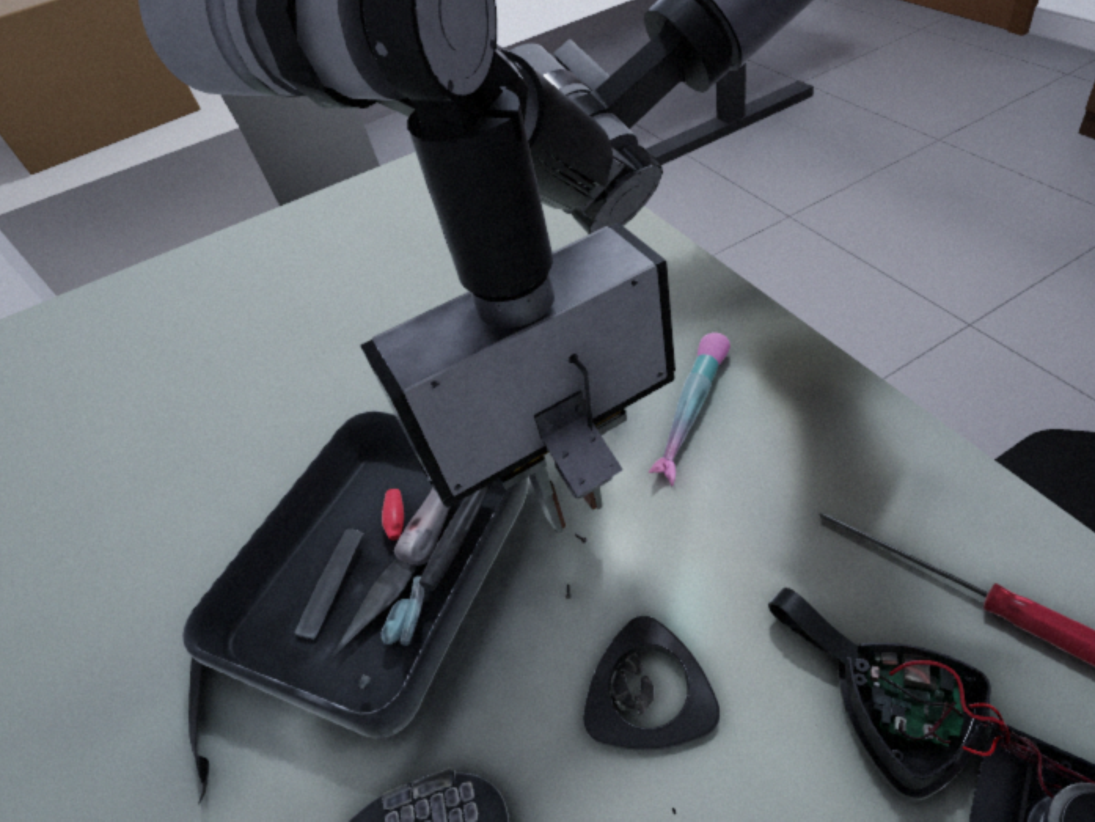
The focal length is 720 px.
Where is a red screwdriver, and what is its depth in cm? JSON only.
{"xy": [1092, 648], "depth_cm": 37.8}
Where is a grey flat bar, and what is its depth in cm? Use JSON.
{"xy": [347, 541], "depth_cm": 48.7}
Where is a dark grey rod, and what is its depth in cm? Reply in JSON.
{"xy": [453, 535], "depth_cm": 46.6}
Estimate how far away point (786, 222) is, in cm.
197.4
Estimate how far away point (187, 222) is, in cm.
113.3
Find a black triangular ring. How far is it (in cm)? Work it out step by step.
Pixel: (701, 712)
Edge pixels: (651, 616), (651, 749)
Size in the image = 749 − 616 = 133 px
True size ≈ 7.2 cm
Depth = focal length × true size ÷ size in the image = 720 × 7.2 ÷ 133 = 39.0 cm
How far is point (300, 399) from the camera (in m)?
0.62
